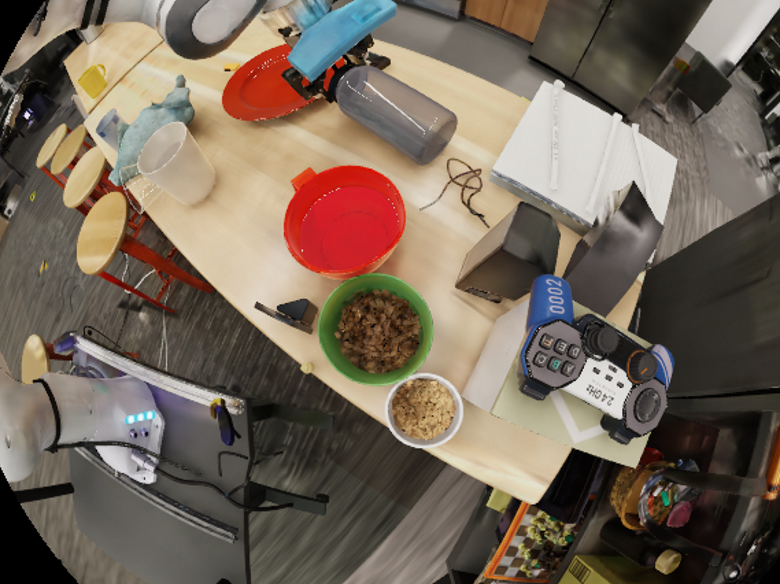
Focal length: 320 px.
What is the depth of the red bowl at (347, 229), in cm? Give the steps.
Physical size ≈ 14.2 cm
Edge pixels: (283, 222), (405, 222)
Size in pixels = 405 − 283 = 122 px
Depth = focal length × physical size / size in pixels = 320 × 14.2 / 122 = 37.2 cm
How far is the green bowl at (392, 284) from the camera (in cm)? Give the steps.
Physical size ≈ 12.3 cm
Edge pixels: (318, 329), (433, 329)
Size in pixels = 433 − 318 = 115 px
Depth = focal length × physical size / size in pixels = 320 × 12.3 / 115 = 34.2 cm
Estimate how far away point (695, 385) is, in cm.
39.4
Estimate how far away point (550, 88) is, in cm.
44.8
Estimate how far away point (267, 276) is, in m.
0.40
